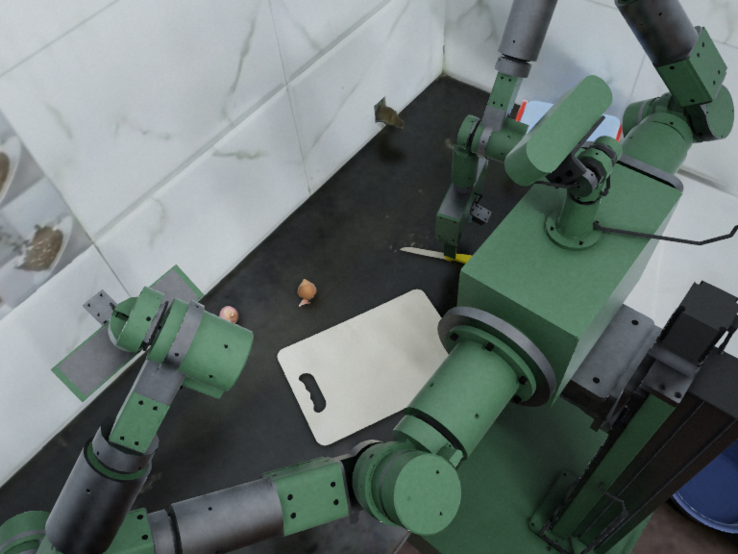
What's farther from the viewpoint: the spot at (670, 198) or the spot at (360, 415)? the spot at (360, 415)
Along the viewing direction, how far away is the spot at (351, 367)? 1.154 meters
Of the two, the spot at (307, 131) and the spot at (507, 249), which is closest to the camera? the spot at (507, 249)
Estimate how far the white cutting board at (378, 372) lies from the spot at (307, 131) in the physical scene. 0.504 meters
